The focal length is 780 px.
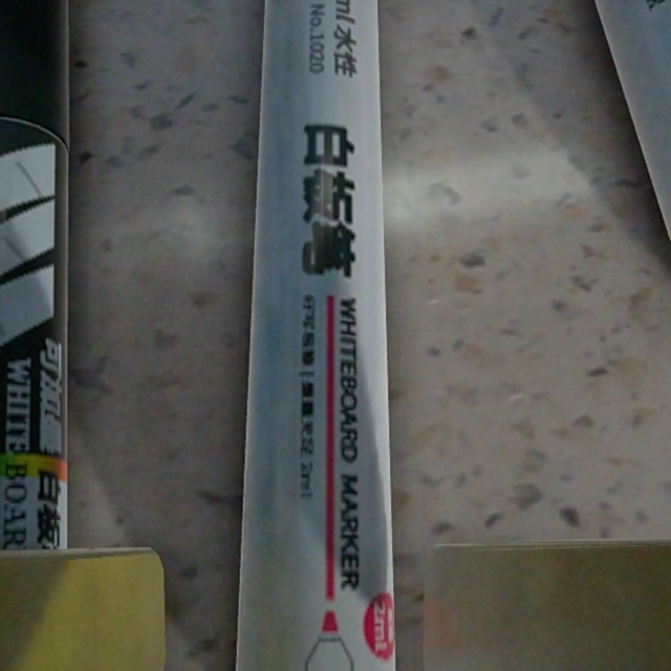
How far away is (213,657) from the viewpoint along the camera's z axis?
9.0 cm

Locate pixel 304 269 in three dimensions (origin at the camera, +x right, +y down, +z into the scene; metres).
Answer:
(-0.003, -0.007, 0.087)

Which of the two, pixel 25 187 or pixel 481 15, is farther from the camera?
pixel 481 15

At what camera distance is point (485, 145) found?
0.111 metres

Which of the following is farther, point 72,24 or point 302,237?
point 72,24

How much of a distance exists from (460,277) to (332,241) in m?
0.024

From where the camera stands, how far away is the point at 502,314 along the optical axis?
103 mm

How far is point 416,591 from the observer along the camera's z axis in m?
0.092

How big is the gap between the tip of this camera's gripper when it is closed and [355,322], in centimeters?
3.2

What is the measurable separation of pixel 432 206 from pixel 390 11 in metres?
0.033

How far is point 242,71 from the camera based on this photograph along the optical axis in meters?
0.114

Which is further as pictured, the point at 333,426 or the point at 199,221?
the point at 199,221

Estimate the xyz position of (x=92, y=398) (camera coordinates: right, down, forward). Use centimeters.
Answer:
(-3.1, 0.8, 9.9)

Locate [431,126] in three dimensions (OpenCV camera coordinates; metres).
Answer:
(0.014, -0.030, 0.111)

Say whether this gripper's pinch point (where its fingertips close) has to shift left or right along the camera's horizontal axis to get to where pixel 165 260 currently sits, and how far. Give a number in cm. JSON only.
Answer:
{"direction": "left", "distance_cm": 1.9}

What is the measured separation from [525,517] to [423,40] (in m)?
0.070

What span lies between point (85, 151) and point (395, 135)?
0.145ft

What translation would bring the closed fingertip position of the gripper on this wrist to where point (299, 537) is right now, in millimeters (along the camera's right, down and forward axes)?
(1, -8, 0)

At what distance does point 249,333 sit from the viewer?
0.102 m

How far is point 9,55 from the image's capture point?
0.318 feet

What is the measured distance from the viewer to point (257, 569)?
7.9 centimetres

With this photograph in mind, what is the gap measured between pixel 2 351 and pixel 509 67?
80 millimetres

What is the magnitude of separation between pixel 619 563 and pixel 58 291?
8.0 cm

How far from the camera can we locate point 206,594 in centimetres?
9.2

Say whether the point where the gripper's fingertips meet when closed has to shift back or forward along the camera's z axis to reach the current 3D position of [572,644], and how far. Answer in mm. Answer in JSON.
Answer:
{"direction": "back", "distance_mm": 45}
